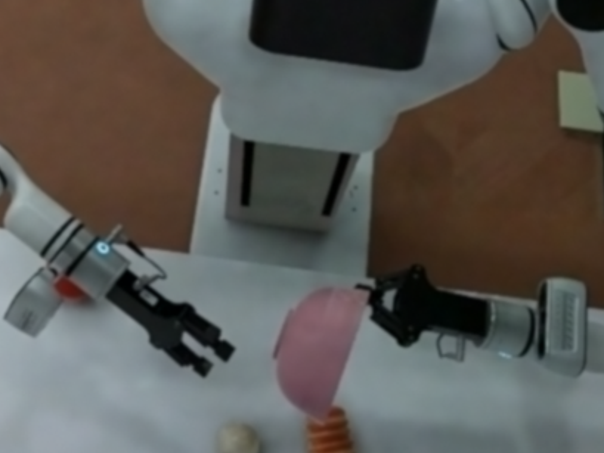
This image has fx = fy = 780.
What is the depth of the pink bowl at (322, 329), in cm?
79.9
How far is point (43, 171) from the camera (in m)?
2.03
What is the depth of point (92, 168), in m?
2.04
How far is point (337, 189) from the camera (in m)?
1.47
